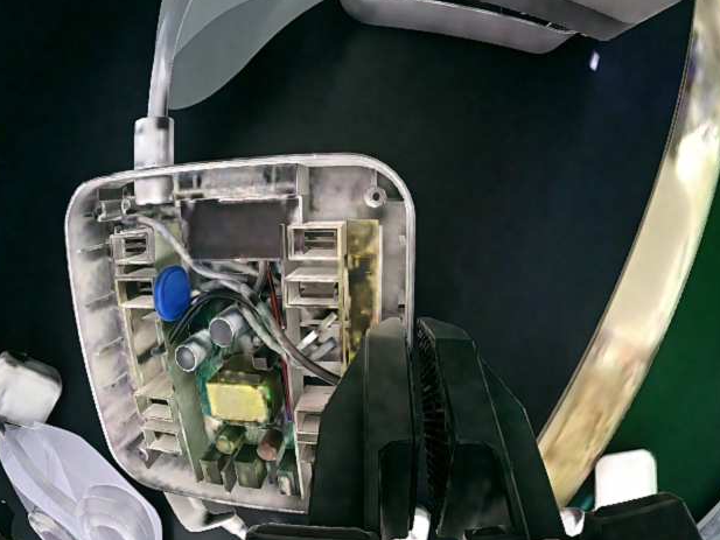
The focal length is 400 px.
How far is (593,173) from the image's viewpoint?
6.16 inches

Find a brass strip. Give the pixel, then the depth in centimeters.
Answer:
(369, 242), 10.2 centimeters

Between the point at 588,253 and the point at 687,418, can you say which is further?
the point at 687,418

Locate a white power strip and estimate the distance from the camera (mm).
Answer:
(124, 304), 100 mm

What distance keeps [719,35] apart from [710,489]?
329 mm

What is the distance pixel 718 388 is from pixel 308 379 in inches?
10.38

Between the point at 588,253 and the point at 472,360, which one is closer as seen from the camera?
the point at 472,360

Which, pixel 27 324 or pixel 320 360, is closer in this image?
pixel 320 360

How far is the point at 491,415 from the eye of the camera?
0.173ft

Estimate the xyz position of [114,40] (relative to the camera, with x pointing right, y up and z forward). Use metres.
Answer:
(-0.113, 0.106, 0.140)

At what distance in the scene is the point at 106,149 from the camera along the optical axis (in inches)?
5.77

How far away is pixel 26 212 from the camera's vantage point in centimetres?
14.8

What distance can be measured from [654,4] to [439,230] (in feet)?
0.380

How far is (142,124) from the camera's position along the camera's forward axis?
96 mm

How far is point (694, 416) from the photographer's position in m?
0.182

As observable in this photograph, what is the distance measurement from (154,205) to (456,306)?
120mm

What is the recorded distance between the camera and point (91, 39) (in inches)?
5.45

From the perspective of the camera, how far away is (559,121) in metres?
0.153

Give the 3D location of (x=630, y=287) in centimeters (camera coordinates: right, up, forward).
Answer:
(12.9, -0.7, 16.1)
